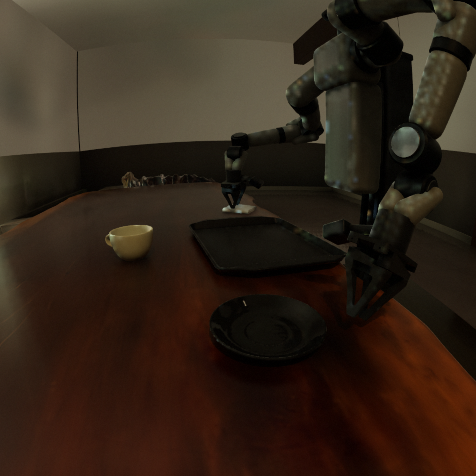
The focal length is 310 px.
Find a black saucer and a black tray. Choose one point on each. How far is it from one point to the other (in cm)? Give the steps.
Black saucer: at (245, 330), depth ≈ 40.3 cm
Black tray: at (265, 243), depth ≈ 76.8 cm
Difference across the image ≈ 16.6 cm
Depth difference = 76.8 - 40.3 = 36.5 cm
Distance = √(difference across the image² + depth difference²) = √(16.6² + 36.5²) = 40.1 cm
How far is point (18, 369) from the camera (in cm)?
32.0
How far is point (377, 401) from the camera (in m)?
0.269
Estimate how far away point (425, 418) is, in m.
0.234
